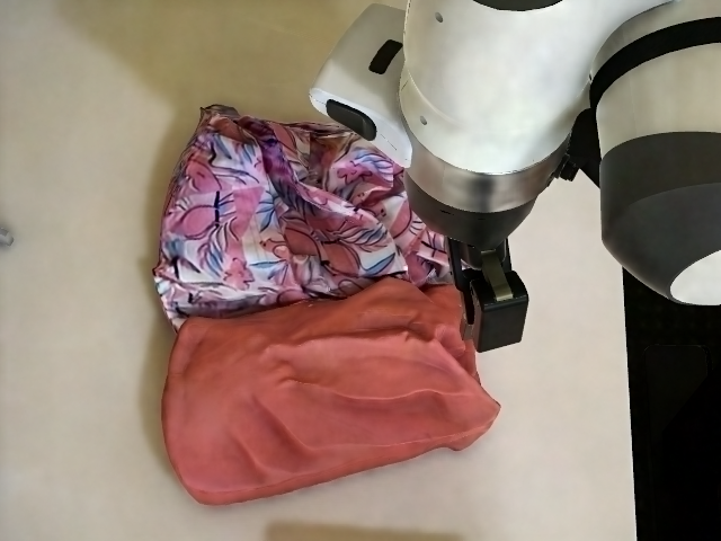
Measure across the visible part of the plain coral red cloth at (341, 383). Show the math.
Real span: about 23.8 cm
Edge pixels: (161, 420), (475, 357)
Span in pixels = sqrt((475 - 161)^2 + (420 - 357)^2) = 320 px
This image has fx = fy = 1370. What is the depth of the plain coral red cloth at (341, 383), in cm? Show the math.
Depth = focal length * real span / span in pixels = 1370 * 23.8 / 320 = 101.9 cm
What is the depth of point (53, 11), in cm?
122.5
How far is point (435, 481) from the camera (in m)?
1.065
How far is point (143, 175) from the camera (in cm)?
116.4
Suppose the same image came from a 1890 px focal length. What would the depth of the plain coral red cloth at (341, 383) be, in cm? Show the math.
Depth = focal length * real span / span in pixels = 1890 * 23.8 / 320 = 140.6 cm
